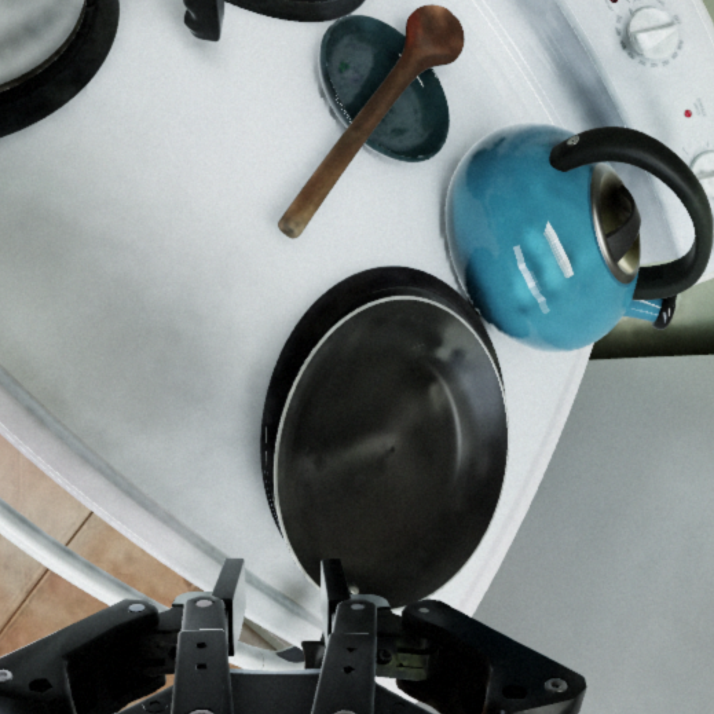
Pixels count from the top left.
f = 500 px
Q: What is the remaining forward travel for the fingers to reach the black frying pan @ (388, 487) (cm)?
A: 15.7 cm from the fingertips.
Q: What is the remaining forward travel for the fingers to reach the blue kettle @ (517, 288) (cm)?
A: 15.6 cm from the fingertips.
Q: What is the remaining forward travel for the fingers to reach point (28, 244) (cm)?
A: 5.3 cm from the fingertips.
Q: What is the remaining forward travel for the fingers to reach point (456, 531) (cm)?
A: 17.0 cm from the fingertips.
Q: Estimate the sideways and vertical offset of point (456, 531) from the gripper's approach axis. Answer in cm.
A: The gripper should go 12.4 cm to the right and 4.2 cm down.
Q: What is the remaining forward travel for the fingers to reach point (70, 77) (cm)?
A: 5.4 cm from the fingertips.
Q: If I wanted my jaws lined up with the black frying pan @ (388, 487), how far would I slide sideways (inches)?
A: 2.7 in to the right.
